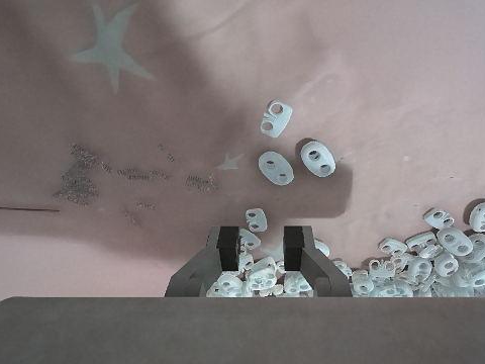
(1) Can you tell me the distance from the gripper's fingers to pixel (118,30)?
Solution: 4.5in
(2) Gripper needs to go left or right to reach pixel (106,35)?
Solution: left
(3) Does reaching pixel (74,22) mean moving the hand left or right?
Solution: left
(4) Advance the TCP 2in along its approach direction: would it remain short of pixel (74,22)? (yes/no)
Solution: no
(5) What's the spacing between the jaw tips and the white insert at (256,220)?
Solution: 0.8in
